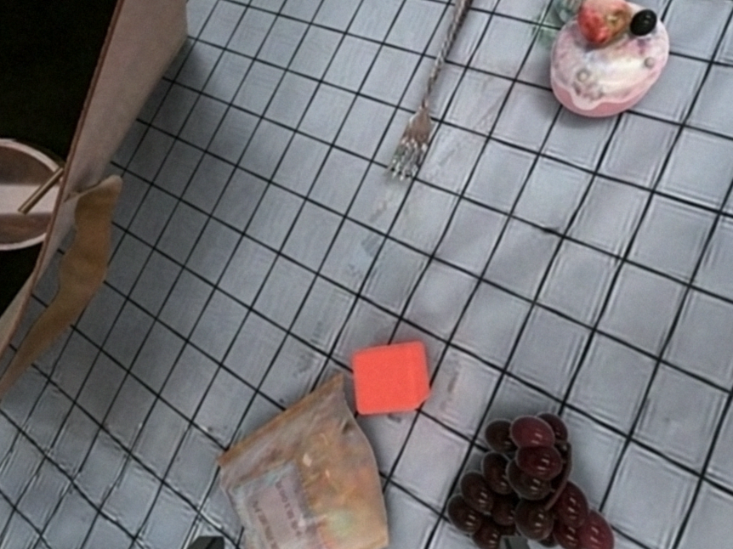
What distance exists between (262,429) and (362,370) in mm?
95

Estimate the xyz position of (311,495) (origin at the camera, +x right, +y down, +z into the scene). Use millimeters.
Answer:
(-24, 118, 227)

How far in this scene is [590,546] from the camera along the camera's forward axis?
0.601 ft

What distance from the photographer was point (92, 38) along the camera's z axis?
13.78 inches

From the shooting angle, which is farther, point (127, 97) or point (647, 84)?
point (127, 97)

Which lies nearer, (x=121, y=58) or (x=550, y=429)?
(x=121, y=58)

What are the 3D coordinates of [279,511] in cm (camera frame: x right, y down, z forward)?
(-4.2, 12.6, 23.1)

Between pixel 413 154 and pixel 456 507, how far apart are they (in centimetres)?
22.8

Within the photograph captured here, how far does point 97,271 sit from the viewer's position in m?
0.31

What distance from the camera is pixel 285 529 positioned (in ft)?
0.75

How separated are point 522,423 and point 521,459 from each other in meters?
0.02

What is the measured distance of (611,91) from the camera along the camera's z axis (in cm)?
19.4

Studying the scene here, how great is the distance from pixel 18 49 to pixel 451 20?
0.36 m

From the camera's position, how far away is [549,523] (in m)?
0.19

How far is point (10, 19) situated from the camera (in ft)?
1.07

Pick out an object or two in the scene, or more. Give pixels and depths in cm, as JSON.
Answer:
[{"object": "fork", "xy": [418, 121], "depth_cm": 26.9}, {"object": "pink cake", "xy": [584, 57], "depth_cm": 19.6}, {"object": "dark red grapes", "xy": [539, 451], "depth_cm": 19.3}]

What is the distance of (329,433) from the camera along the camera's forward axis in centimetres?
24.1
